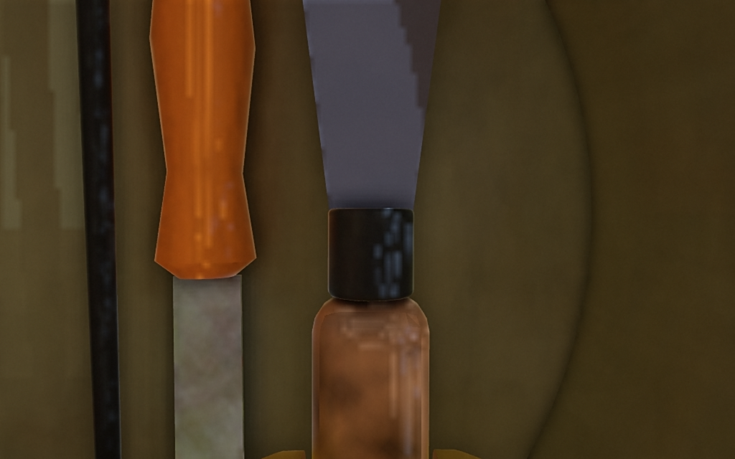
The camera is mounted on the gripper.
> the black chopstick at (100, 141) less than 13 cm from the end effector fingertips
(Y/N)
Y
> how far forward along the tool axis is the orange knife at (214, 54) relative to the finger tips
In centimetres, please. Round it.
4
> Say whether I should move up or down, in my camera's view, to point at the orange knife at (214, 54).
up
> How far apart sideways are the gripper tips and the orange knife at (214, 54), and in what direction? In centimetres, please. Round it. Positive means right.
-3
